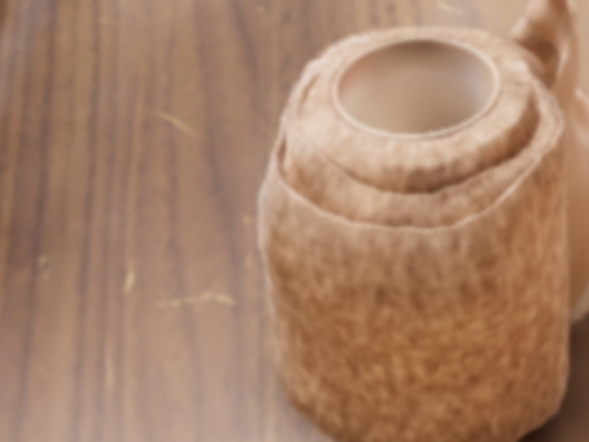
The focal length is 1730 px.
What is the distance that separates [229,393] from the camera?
0.407m

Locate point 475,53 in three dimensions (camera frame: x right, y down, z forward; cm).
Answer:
(3.6, -3.4, 36.3)

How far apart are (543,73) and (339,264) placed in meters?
0.126

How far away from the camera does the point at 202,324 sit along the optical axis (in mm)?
425

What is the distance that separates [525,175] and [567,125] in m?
0.052

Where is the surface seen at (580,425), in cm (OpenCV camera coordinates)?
(6.2, 4.5, 39.1)

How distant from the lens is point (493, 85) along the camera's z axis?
1.179 feet

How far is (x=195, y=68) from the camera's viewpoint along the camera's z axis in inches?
19.85

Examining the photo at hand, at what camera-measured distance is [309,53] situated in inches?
19.85

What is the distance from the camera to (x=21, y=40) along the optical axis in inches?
20.62

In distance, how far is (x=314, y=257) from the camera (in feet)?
1.148

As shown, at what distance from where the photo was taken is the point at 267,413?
40.1 centimetres

